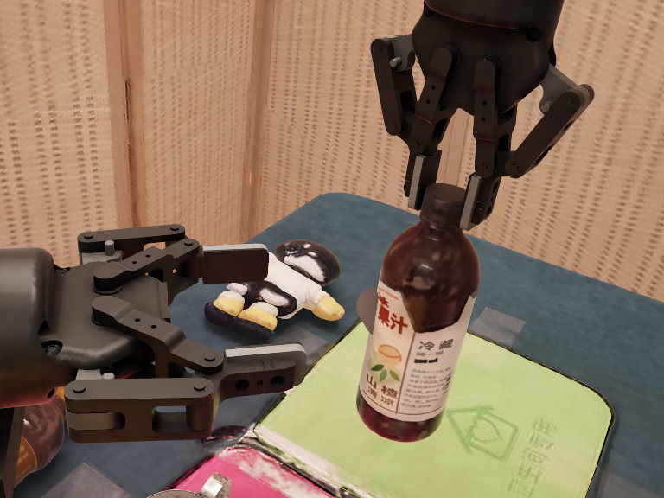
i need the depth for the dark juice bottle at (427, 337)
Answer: 0.44 m
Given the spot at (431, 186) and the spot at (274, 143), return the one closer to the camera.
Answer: the spot at (431, 186)
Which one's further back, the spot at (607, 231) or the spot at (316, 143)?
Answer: the spot at (316, 143)
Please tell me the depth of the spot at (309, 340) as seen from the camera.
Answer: 0.76 m
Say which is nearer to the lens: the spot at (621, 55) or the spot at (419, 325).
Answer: the spot at (419, 325)
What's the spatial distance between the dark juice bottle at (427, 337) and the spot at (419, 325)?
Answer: 0.01 m
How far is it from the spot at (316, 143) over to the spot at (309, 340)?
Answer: 0.87 m
